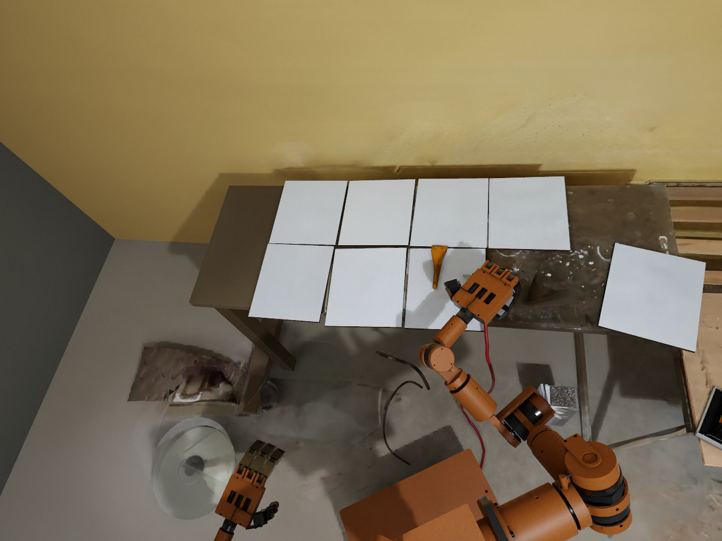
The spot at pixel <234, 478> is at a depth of 1.6 m.
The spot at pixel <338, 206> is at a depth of 1.8 m.
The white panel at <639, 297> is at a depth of 1.4 m.
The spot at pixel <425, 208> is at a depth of 1.7 m.
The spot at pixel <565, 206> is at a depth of 1.6 m.
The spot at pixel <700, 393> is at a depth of 1.5 m.
